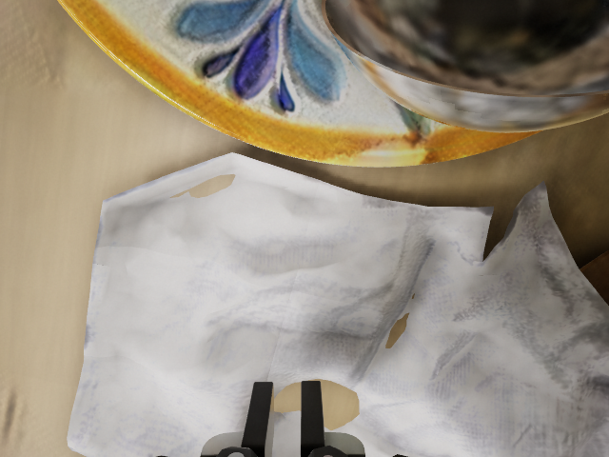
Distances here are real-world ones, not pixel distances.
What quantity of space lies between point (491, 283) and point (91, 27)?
169 millimetres

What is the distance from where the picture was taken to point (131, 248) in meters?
0.19

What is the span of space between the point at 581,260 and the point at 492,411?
2.84 inches

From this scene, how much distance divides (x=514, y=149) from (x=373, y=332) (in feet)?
0.30

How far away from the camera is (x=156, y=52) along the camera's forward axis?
0.16 m

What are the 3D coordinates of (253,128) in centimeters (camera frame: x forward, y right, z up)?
(16.8, -1.8, 3.5)

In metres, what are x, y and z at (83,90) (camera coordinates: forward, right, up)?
(0.183, -0.084, 0.052)

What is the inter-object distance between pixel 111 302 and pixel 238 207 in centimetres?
6.3

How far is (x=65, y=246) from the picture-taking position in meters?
0.20

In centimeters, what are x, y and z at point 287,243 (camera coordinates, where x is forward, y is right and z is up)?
(19.0, -0.7, -0.6)

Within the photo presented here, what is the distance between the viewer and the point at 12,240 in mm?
197

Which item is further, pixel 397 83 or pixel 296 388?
pixel 296 388

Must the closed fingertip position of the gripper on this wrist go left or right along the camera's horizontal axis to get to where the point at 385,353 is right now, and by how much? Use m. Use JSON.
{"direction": "right", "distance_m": 0.041}

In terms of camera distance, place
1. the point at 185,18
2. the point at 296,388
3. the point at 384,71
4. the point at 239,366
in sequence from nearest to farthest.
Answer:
the point at 384,71, the point at 185,18, the point at 239,366, the point at 296,388

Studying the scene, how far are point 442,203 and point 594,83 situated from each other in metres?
0.07

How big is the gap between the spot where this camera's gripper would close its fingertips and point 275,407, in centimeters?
4.2

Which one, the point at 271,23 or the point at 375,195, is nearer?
the point at 271,23

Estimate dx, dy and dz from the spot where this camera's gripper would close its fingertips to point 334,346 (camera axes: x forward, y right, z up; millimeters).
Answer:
(24, 18, 16)

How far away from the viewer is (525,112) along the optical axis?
103 mm

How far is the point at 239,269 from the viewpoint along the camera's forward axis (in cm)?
18.8

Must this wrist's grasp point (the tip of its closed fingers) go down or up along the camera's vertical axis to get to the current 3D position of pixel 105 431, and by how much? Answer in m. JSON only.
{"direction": "down", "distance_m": 0.022}

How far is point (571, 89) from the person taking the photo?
0.462 ft

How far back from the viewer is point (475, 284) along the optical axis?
0.19 metres

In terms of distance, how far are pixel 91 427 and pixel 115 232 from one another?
0.09 metres

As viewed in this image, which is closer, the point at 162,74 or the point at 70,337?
the point at 162,74

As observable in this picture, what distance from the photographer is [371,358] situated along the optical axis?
0.21 meters

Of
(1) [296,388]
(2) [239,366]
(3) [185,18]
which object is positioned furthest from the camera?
(1) [296,388]
